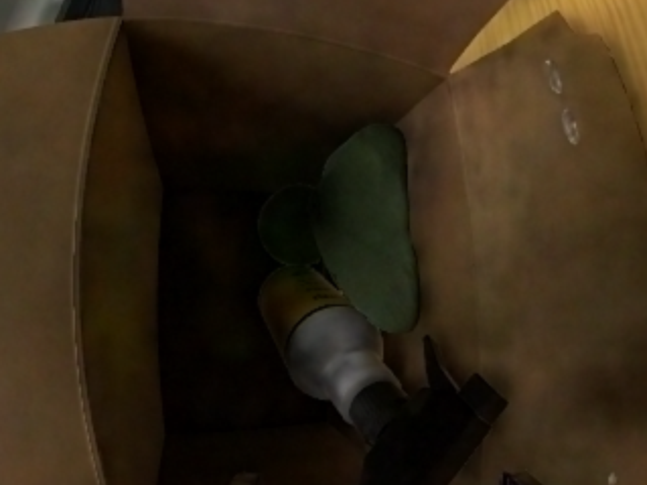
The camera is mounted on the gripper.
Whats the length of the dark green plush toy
108 mm
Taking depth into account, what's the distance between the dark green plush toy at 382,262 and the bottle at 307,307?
62 mm
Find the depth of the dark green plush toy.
209 mm
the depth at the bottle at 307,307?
238 mm
